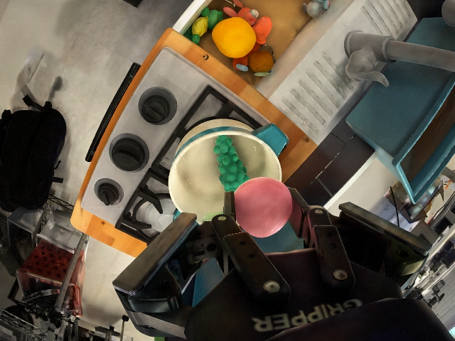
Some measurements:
Q1. What distance is the brown toy at pixel (257, 65) from the robot's fingertips, in cm? Return JSON.
A1. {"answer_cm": 24.0}

Q2. What's the offset between my fingertips and the tap spout at pixel (426, 52), per axis of my own frame, in cm? Return JSON. Count right and up and forward as positive.
A2. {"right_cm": 17.6, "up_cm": 14.1, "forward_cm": 0.9}

Q3. How far in front of the end effector tip, along its axis, is the stove knob at pixel (104, 193), in cm? Return JSON.
A3. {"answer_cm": 12.6}

Q4. what sideways move puts the gripper in line with the stove knob at pixel (104, 193), in cm? Return JSON. Count right as positive.
A4. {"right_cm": -19.8}

